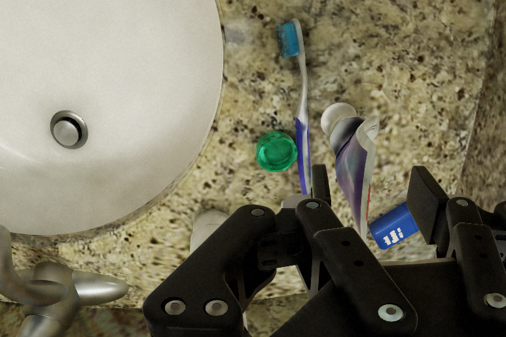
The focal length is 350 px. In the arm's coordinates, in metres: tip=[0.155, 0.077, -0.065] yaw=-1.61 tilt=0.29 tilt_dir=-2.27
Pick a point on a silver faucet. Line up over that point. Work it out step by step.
Silver faucet: at (52, 294)
Where the gripper would land: (359, 169)
Offset right in the picture ≈ -0.255 m
Offset up in the picture ≈ -0.155 m
Picture right, in the arm's axes = (cos(yaw), sin(yaw)) = (cos(-1.61), sin(-1.61)) = (-0.039, -0.999)
Picture up, in the arm's axes = (-sin(yaw), cos(yaw)) = (0.999, -0.039)
Move = offset right * picture right + offset up * picture up = -0.255 * (-0.039, -0.999) + (-0.155) * (0.999, -0.039) = (-0.145, 0.261) m
Target = tip + move = (0.155, 0.077) + (-0.145, 0.261) = (0.010, 0.338) m
Distance to move = sqrt((-0.145)^2 + 0.261^2) = 0.299 m
Lined up already (within 0.02 m)? 0.299 >= 0.02, so no
